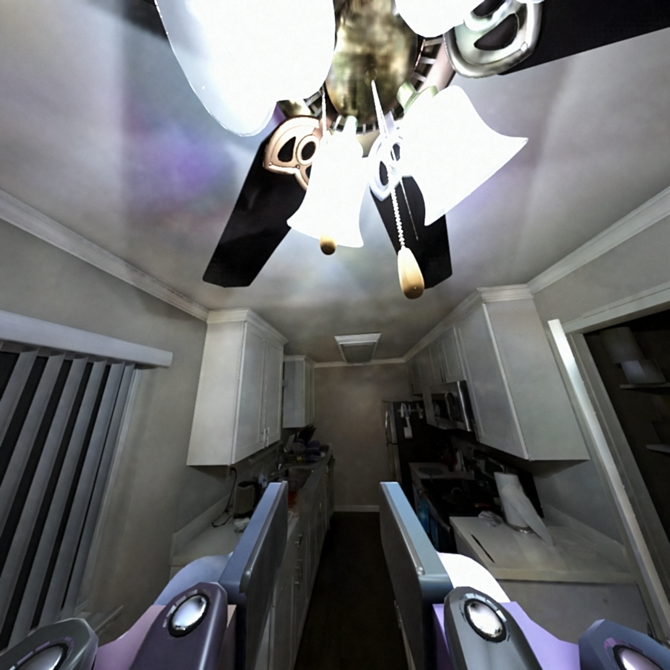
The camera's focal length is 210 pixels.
From the wrist camera's point of view, how high or low is point column 381, row 57 relative to the gripper's aim? A rough figure will do. Don't use digits.

up thirty-nine centimetres

Forward distance along the approach axis, fingertips to point column 381, row 57? A rough figure will do. Don't use digits.

eleven centimetres

How far left or right should I steer the arm to line up with point column 381, row 57? A rough figure will do. Don't use digits.

right five centimetres

